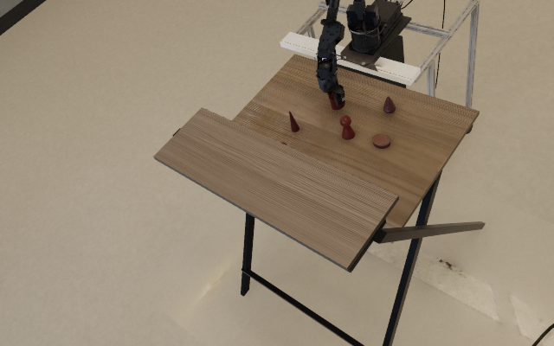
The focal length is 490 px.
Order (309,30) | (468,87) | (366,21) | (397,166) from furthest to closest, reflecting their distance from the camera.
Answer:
(468,87), (309,30), (366,21), (397,166)

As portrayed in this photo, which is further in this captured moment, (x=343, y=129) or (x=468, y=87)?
(x=468, y=87)

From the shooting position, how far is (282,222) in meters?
1.092

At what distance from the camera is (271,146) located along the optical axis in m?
1.237

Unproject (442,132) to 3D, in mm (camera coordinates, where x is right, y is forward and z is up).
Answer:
(435, 1285, 106)

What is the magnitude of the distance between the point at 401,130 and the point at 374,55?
32.6 cm

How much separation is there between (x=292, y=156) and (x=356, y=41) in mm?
527

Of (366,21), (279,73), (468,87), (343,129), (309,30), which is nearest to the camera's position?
(343,129)

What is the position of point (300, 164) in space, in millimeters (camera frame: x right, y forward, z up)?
(57, 1177, 20)

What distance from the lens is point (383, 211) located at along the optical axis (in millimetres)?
1043

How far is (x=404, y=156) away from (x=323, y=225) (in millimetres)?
350

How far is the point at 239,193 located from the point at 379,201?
332mm

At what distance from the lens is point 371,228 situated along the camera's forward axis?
1026 mm

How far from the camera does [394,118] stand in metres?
1.355

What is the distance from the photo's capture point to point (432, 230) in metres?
1.304

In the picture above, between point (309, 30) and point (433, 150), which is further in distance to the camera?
point (309, 30)

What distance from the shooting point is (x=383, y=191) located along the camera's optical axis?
1074 mm

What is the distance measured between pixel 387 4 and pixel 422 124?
47.4cm

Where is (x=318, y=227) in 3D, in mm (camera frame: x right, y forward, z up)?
(91, 1061, -117)

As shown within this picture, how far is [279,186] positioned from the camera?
115.5cm

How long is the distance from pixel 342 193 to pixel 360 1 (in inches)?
24.70

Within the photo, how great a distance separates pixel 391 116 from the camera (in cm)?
136.3
